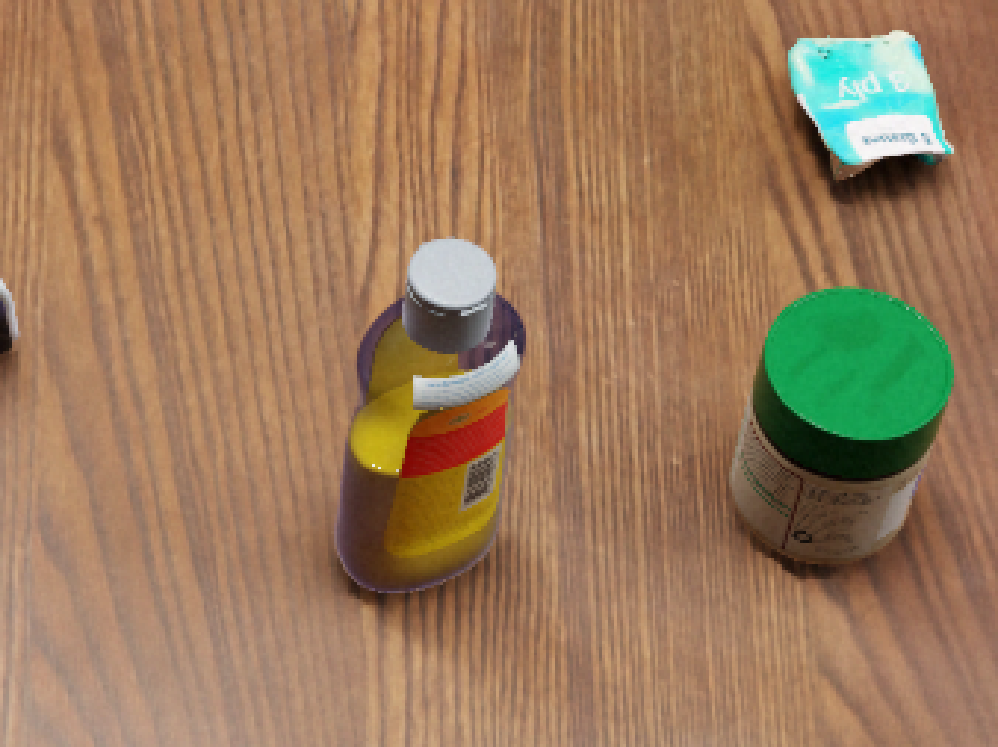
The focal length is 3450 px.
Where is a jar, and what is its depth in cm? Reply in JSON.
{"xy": [825, 518], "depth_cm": 123.3}
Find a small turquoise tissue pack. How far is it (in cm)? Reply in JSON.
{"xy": [860, 125], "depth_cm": 135.3}
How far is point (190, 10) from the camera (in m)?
1.41
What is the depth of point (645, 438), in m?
1.29
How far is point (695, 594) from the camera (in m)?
1.25
